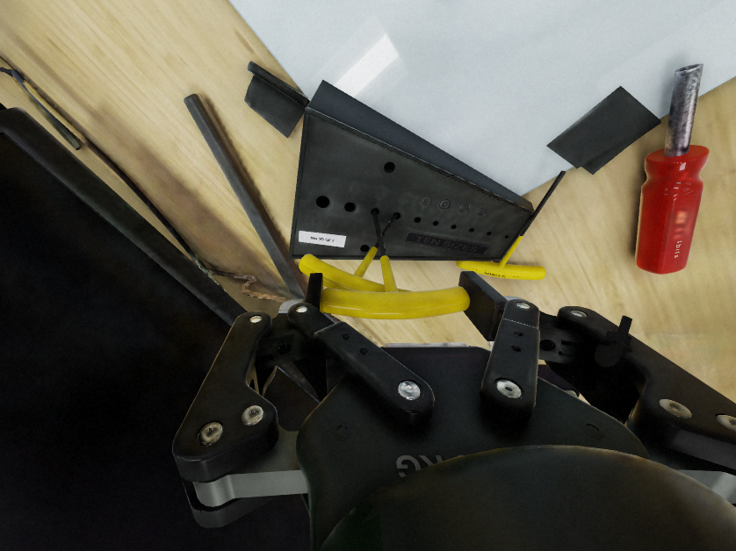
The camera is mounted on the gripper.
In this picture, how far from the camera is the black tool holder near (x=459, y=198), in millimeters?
226 millimeters.

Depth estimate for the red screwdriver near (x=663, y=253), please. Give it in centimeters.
24.5 centimeters.

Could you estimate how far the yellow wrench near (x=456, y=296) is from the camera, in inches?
6.0 inches.

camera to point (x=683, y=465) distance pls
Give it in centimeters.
8.0 centimeters.

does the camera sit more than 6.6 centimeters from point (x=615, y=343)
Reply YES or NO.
YES.

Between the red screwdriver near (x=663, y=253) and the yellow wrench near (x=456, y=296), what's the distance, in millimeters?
206 millimeters.

